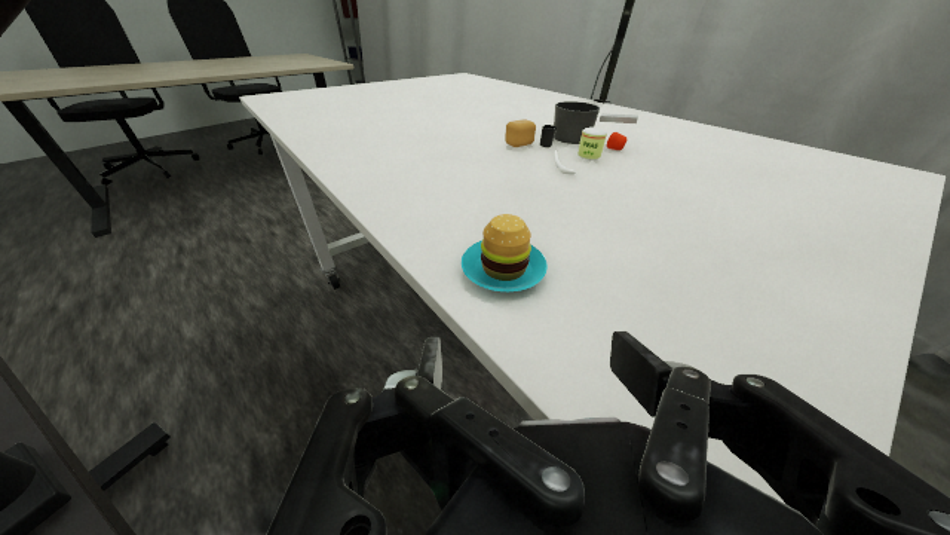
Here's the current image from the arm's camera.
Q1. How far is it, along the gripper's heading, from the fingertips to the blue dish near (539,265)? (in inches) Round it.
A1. 7

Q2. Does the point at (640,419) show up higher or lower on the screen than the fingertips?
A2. Lower

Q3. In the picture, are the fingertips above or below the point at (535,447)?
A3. Above

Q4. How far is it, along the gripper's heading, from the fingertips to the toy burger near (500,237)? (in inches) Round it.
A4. 6

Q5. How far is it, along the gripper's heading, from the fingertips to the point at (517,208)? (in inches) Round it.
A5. 13

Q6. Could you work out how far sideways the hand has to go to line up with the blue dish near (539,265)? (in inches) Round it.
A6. 2 right

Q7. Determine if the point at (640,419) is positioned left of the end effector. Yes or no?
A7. No

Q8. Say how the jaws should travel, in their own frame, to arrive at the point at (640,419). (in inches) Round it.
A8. 4 right, 3 down, 1 forward

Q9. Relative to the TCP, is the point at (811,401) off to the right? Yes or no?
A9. Yes

